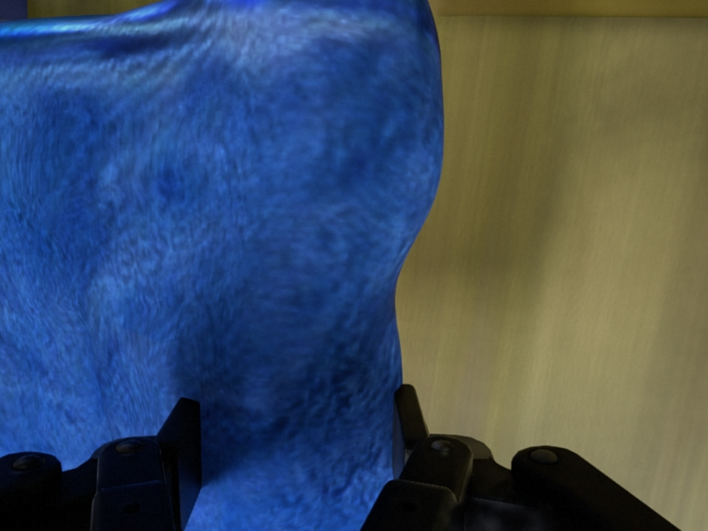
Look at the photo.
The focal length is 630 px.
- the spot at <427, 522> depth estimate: 3.7 inches
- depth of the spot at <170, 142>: 6.0 inches
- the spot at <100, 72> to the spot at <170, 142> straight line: 1.5 inches
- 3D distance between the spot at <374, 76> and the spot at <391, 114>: 0.4 inches
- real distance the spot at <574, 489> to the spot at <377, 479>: 2.6 inches
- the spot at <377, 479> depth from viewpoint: 6.5 inches
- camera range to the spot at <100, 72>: 6.8 inches
